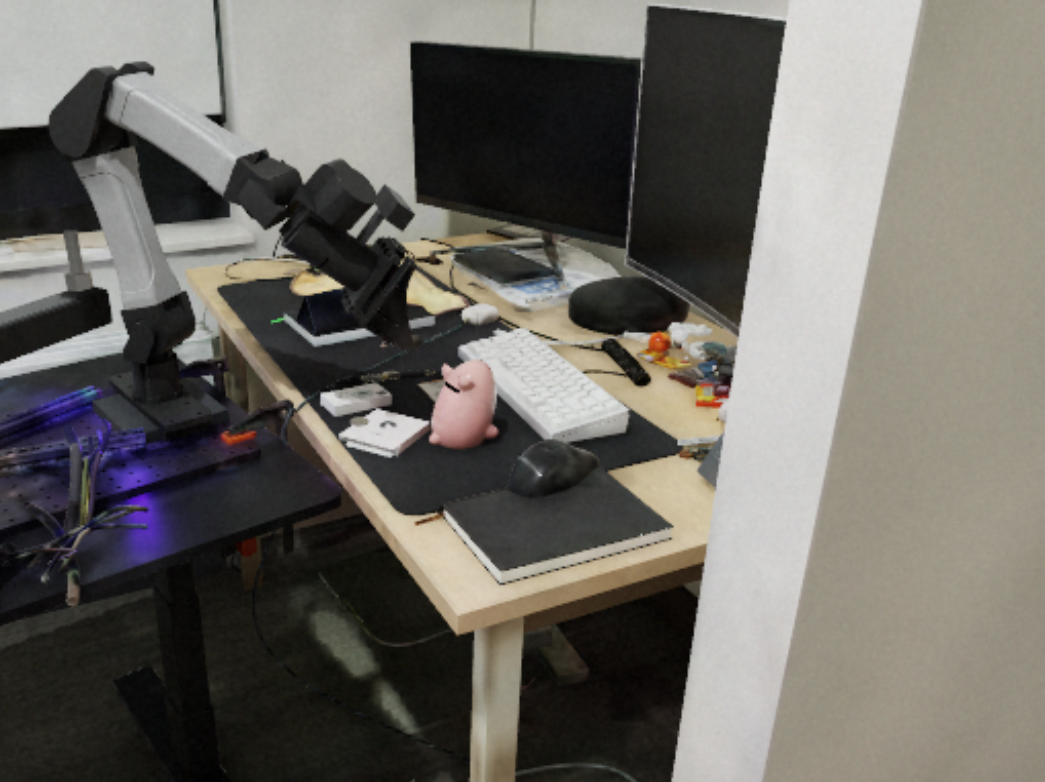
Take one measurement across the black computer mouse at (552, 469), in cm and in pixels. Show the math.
True size: about 6.9 cm
Endpoints: (542, 439), (560, 492)
Size in the image = sqrt((560 - 542)^2 + (492 - 439)^2) = 56 px
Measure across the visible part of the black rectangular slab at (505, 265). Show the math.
True size: about 15.2 cm
Endpoints: (464, 265), (546, 265)
Size in the image = 546 - 464 = 82 px
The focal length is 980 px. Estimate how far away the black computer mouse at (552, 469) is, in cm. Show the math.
Distance from the camera = focal length * true size / size in the image = 980 * 6.9 / 56 = 120.8 cm
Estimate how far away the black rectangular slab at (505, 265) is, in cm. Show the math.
Distance from the camera = focal length * true size / size in the image = 980 * 15.2 / 82 = 181.7 cm
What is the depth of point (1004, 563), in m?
0.892
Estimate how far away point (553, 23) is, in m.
2.145
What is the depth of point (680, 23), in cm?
143.0
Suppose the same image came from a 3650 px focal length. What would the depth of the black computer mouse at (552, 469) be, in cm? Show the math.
Distance from the camera = focal length * true size / size in the image = 3650 * 6.9 / 56 = 449.7 cm
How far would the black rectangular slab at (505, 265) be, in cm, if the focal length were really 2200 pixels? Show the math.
Distance from the camera = focal length * true size / size in the image = 2200 * 15.2 / 82 = 407.8 cm
